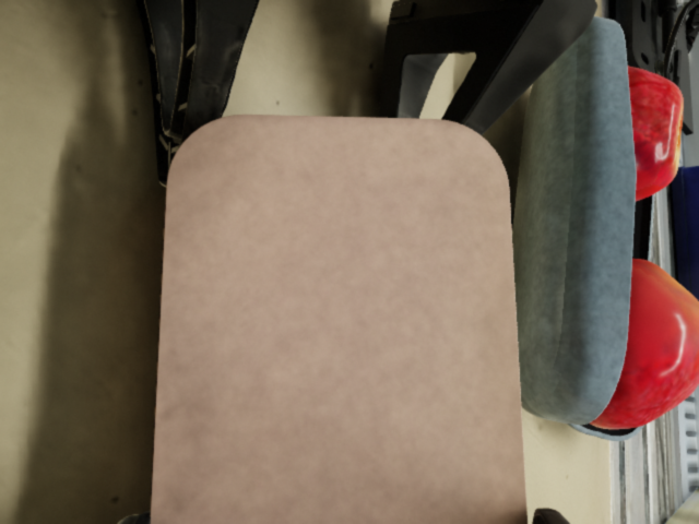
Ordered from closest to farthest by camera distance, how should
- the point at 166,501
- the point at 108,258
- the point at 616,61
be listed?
the point at 166,501, the point at 108,258, the point at 616,61

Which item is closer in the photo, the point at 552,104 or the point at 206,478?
the point at 206,478

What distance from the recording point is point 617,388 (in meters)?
0.148

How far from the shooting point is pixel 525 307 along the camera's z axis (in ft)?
0.555

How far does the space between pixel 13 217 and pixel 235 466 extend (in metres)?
0.068

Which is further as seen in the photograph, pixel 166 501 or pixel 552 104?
pixel 552 104

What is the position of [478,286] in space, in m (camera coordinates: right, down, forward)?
(0.025, 0.005, 0.094)

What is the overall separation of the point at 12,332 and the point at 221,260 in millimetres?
46

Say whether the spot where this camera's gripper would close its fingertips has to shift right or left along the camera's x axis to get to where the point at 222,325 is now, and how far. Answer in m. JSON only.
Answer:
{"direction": "left", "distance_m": 0.022}

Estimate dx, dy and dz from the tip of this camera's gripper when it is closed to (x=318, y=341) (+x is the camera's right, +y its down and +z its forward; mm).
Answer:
(-5, -37, 0)

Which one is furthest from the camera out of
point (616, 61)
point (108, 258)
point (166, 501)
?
point (616, 61)

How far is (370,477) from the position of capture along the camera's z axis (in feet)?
0.286

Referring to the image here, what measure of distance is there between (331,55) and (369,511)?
5.35 inches

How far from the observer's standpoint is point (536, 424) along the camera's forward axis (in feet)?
0.682

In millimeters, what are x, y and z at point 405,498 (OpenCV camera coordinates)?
(10, 43, 87)

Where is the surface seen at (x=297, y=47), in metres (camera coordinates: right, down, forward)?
(-0.016, -0.068, 0.152)

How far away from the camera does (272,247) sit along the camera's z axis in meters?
0.092

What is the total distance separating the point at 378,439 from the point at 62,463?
66 mm

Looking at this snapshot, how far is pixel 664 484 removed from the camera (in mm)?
286

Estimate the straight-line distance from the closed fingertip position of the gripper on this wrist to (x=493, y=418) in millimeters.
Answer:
36

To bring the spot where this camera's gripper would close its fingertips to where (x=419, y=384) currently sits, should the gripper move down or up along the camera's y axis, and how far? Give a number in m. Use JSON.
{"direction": "up", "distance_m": 0.029}

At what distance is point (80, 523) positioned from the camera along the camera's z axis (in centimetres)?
10.0

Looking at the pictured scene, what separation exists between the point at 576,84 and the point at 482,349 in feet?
0.430

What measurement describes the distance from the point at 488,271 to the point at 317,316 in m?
0.035

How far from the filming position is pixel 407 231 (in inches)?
3.72

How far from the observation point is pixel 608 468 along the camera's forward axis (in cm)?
24.3
